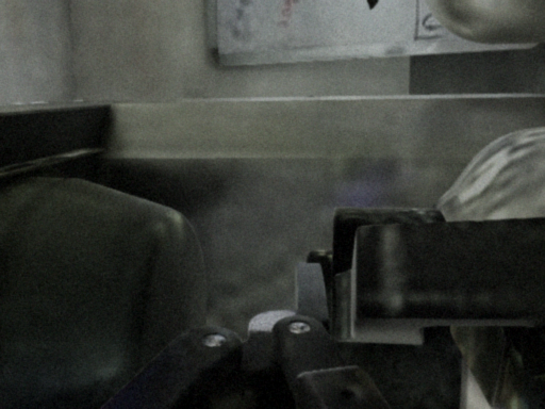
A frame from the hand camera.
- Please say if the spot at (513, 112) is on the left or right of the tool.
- Right
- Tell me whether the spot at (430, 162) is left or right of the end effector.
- Right
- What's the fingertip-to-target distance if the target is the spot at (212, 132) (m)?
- 0.227 m
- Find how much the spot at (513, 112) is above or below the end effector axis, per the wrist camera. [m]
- Up: 0.027 m
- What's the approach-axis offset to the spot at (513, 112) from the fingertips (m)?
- 0.206 m
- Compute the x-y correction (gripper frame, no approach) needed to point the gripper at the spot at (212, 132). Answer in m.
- Left: 0.081 m, up: 0.012 m
